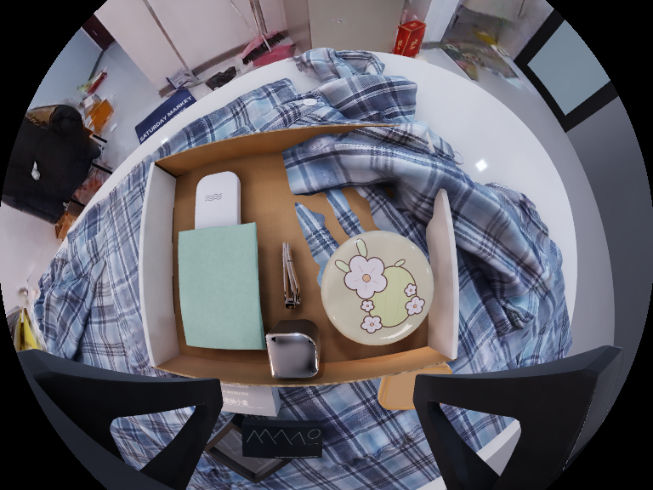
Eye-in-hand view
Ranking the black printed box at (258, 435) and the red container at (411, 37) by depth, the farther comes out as the red container.
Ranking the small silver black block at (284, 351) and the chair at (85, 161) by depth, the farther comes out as the chair.
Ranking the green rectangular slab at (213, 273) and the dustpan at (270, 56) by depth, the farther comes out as the dustpan.
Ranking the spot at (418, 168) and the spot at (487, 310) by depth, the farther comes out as the spot at (487, 310).
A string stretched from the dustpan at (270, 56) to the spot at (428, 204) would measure 146 centimetres.
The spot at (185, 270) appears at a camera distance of 16 centimetres.
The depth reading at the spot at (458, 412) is 16 centimetres.
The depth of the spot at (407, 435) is 16 centimetres.
